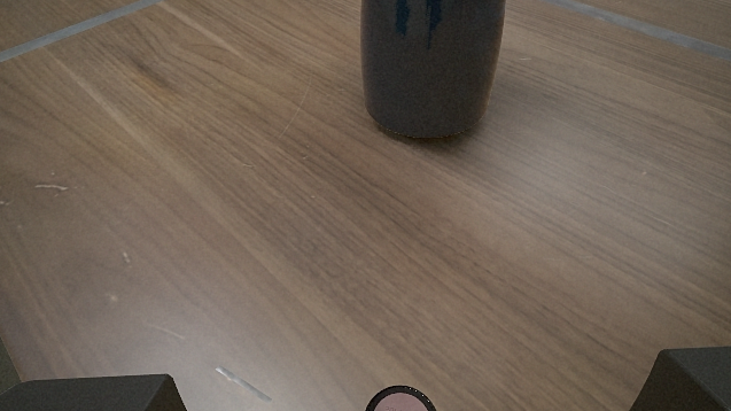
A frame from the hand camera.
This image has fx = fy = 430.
How much distance separates the camera from point (281,5)? Tell me briefly.
That's 0.409 m.
From the camera, how far is point (52,363)? Tell me briefly.
That's 0.193 m.
Need depth of point (54,142) from the camera. Tell me briefly.
Close to 0.291 m.
Now determine: point (333,331) or point (172,176), which is farther from the camera? Tell me briefly.
Looks like point (172,176).
So how far away from us is point (208,170) in this picture? Tell me briefly.
About 0.269 m.
Please report the distance between the lens and point (402,211). Tell me briefly.
It's 0.242 m away.
I want to know how far point (54,142) is from point (52,363). Tell me briefly.
Estimated: 0.164 m.
